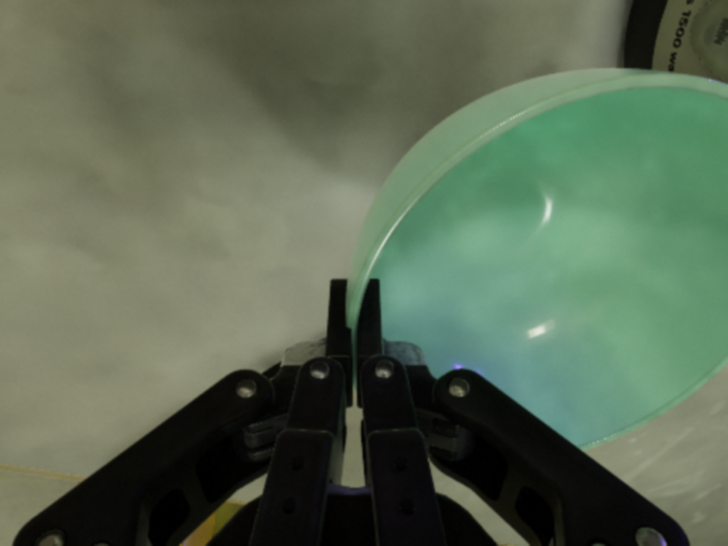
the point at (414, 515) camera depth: 9 cm
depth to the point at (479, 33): 23 cm
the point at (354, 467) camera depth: 42 cm
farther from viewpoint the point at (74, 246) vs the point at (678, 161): The point at (74, 246)
